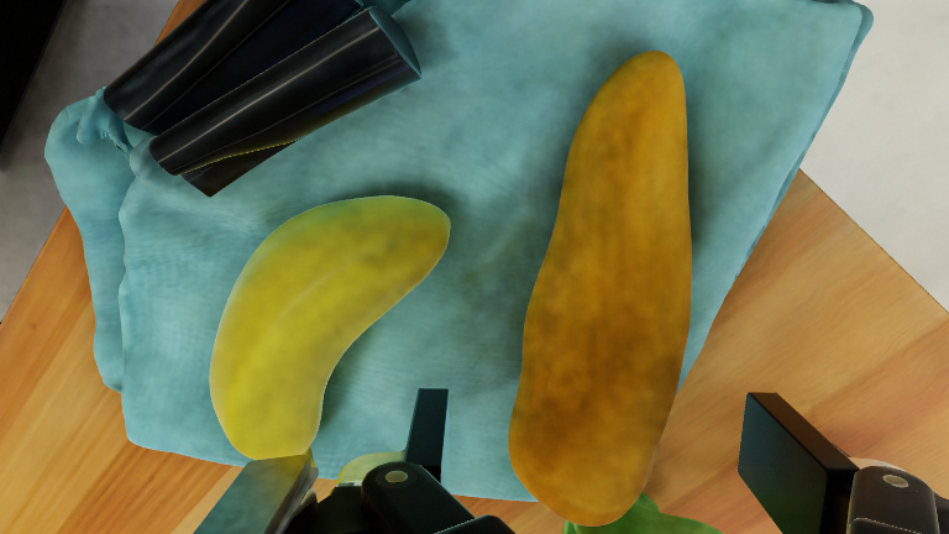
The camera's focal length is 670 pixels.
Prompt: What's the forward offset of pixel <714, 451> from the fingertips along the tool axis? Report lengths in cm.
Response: 3.4 cm or so.

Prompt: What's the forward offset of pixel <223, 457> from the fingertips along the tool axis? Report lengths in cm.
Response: 0.9 cm or so.

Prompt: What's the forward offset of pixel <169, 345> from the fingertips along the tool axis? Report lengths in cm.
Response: 1.1 cm or so.

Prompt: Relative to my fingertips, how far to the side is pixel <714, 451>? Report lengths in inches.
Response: 1.8 in to the right, roughly.

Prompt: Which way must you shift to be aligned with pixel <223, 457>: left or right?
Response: Should be left.

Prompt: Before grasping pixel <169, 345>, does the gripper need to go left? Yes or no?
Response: Yes

